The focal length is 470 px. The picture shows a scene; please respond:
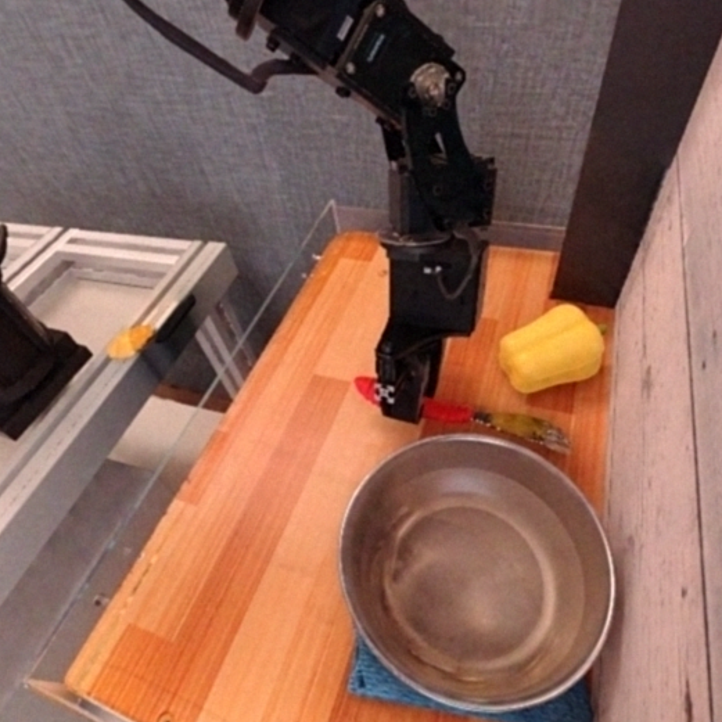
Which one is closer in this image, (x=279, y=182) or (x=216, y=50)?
(x=216, y=50)

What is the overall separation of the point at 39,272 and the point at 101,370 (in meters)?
0.202

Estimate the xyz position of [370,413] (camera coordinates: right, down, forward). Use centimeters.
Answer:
(0.7, 3.8, 32.4)

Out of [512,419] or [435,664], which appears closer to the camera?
[435,664]

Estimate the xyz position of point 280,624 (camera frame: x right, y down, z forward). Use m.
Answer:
(-0.042, 0.140, 0.244)

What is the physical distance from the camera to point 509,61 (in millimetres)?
373

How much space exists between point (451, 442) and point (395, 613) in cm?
9.0

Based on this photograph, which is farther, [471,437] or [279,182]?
[279,182]

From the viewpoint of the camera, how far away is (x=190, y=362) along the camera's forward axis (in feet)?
3.088

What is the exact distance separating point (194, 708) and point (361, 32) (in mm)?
310

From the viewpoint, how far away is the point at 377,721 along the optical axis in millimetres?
211

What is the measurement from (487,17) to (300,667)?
444 millimetres

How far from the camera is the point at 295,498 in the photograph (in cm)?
29.0

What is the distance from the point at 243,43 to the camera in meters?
0.434

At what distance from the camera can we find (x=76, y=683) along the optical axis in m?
0.238

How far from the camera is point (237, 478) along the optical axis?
30.4 cm

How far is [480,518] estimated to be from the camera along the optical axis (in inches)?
10.16

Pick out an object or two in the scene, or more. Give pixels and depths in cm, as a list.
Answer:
- yellow capsicum [548,340]: 29.6 cm
- fork [442,413]: 28.7 cm
- silver metal bowl [492,570]: 24.0 cm
